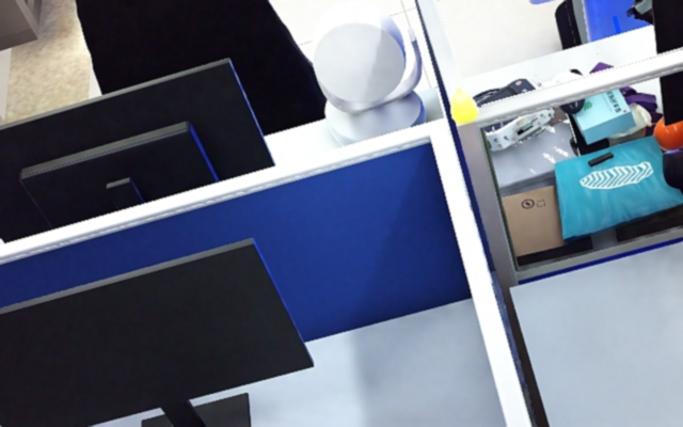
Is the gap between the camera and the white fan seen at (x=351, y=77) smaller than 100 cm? No
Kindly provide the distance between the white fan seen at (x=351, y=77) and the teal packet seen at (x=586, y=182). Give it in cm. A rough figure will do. About 55 cm
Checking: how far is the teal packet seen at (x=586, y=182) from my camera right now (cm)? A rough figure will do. About 230 cm
